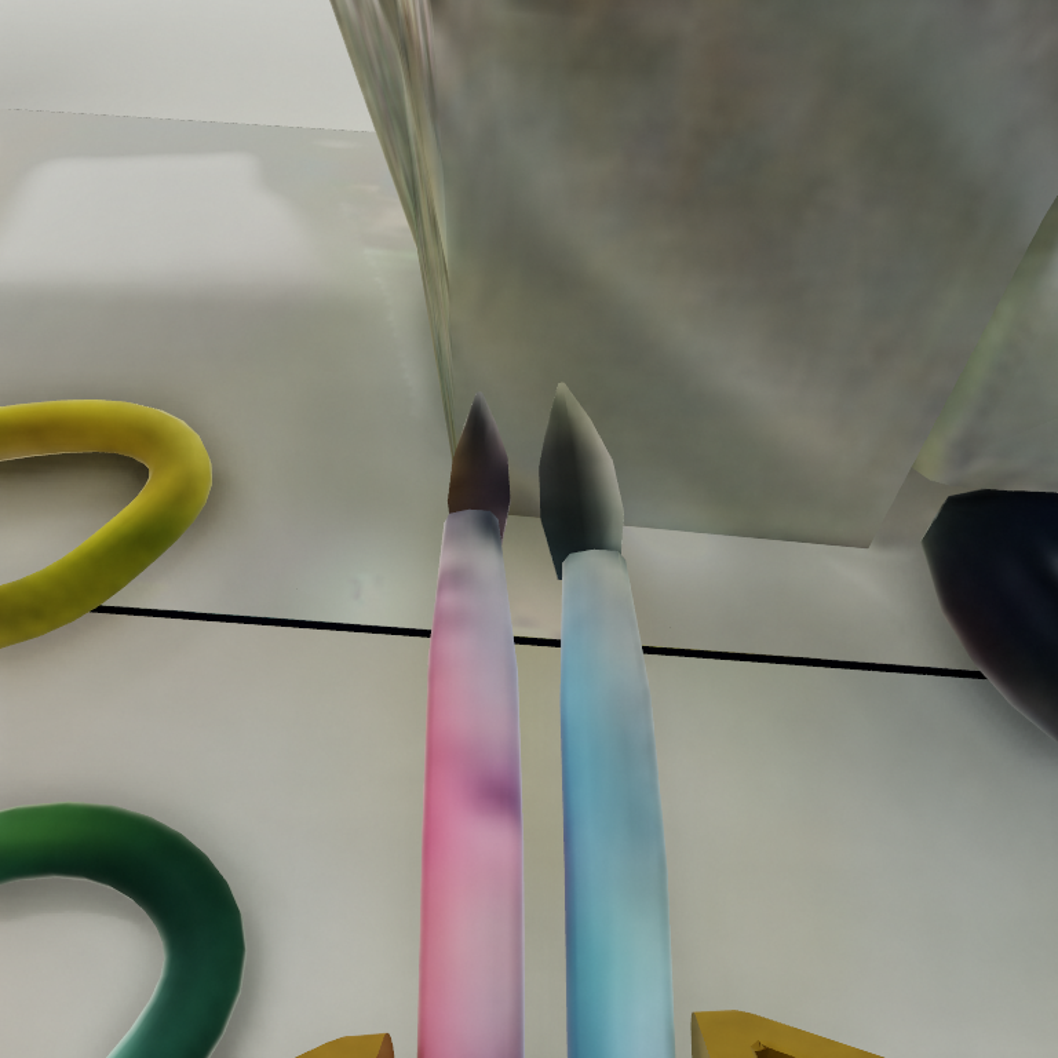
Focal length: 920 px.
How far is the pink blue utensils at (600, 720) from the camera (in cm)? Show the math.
Actual span ≈ 1.0 cm
Edges: (560, 723), (652, 718)
Span in pixels = sqrt((652 - 560)^2 + (723 - 718)^2) = 92 px
Distance from the camera = focal length * actual span / span in pixels = 920 * 1.0 / 92 = 10.0 cm
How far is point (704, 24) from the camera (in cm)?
11.1
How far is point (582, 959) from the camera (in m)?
0.085
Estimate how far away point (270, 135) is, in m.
0.284
